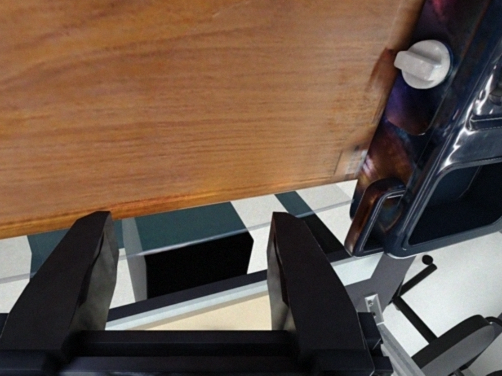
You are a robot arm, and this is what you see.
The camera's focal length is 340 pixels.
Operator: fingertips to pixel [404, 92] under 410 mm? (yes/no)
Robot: yes
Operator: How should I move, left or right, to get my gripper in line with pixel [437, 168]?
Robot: right
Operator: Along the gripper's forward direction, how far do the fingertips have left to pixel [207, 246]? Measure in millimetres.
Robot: roughly 246 mm
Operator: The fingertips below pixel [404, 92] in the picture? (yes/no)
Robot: yes
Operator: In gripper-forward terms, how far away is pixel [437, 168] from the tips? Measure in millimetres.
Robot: roughly 88 mm
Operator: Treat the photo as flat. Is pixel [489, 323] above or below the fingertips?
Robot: below
